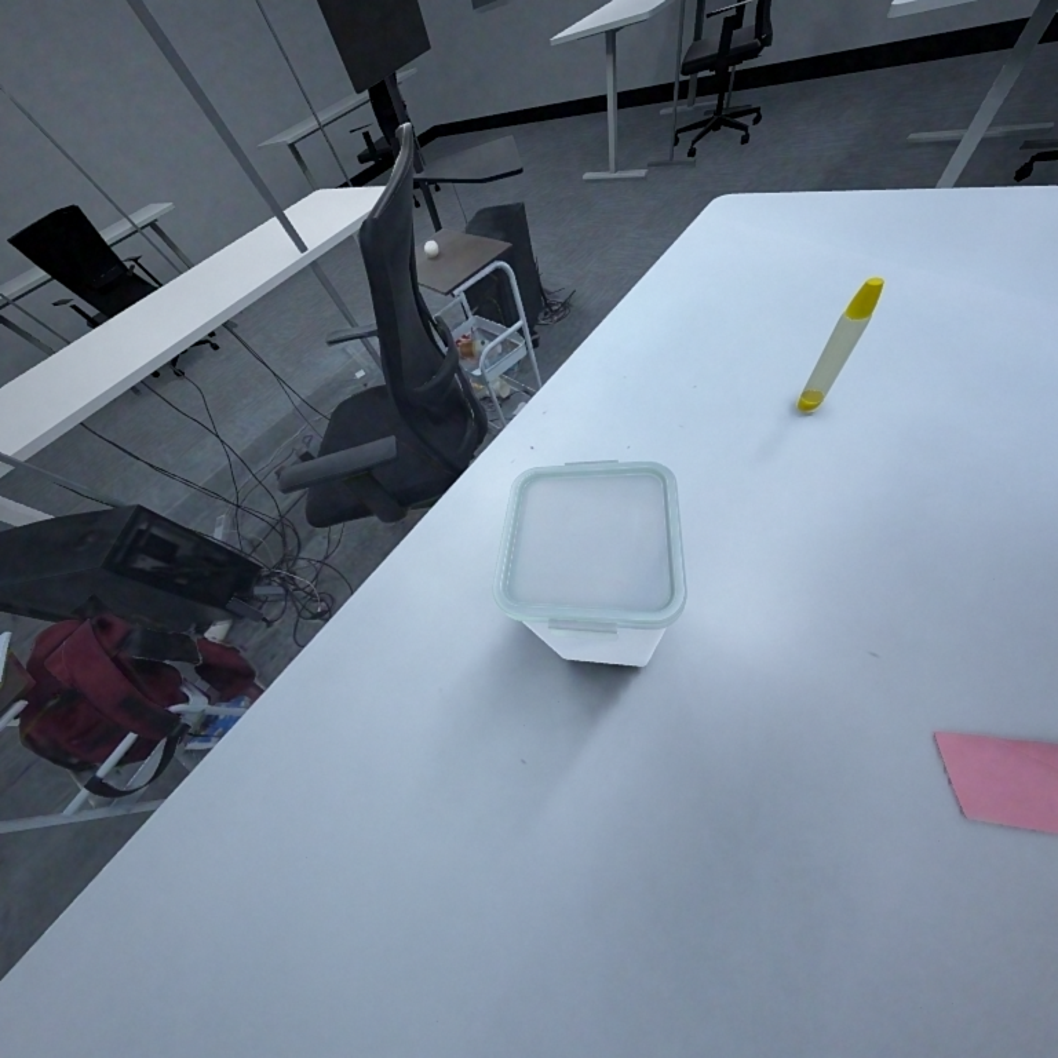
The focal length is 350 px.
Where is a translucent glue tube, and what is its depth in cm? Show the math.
Pixel: (838, 353)
Edges: (802, 411), (854, 319)
Size in pixels = sqrt((854 - 802)^2 + (411 - 319)^2) = 106 px
Real size: about 10.4 cm
Distance from the camera = focal length * real size / size in pixels = 350 * 10.4 / 106 = 34.3 cm
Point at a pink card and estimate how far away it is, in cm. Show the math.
Pixel: (995, 787)
Edges: (991, 822), (1000, 738)
Size in pixels = sqrt((1000 - 991)^2 + (822 - 738)^2) = 84 px
Real size: about 5.4 cm
Distance from the camera = focal length * real size / size in pixels = 350 * 5.4 / 84 = 22.5 cm
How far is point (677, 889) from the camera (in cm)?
24.2
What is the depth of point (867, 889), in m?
0.223
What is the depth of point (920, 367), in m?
0.404
